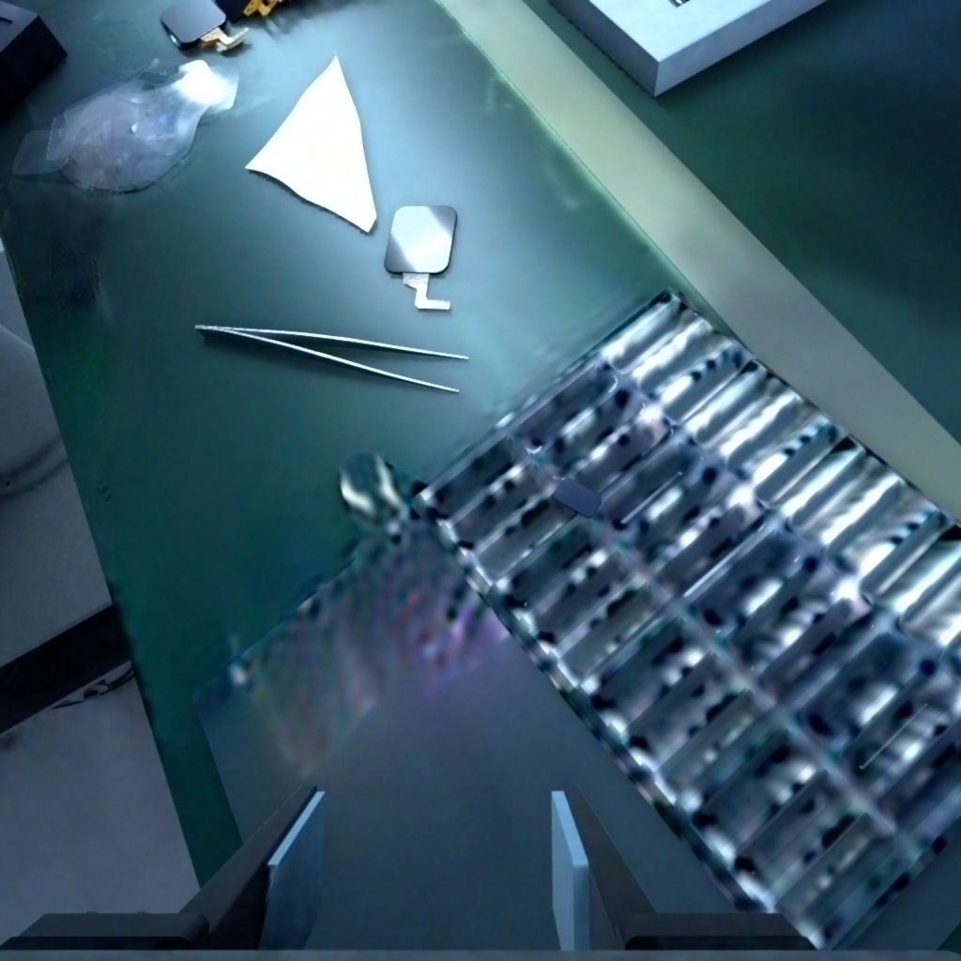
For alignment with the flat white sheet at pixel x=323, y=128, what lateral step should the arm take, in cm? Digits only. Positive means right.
-8
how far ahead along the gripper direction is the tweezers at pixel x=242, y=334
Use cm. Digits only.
13
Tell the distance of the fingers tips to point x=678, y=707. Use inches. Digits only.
4
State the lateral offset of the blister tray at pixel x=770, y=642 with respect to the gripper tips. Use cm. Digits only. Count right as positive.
12
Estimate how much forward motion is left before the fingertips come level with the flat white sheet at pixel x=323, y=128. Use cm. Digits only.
17
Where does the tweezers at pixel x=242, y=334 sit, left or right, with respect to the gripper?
left
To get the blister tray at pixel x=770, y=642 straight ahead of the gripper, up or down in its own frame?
up
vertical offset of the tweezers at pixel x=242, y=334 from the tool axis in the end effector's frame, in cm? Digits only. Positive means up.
18
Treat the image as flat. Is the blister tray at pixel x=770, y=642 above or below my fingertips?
above
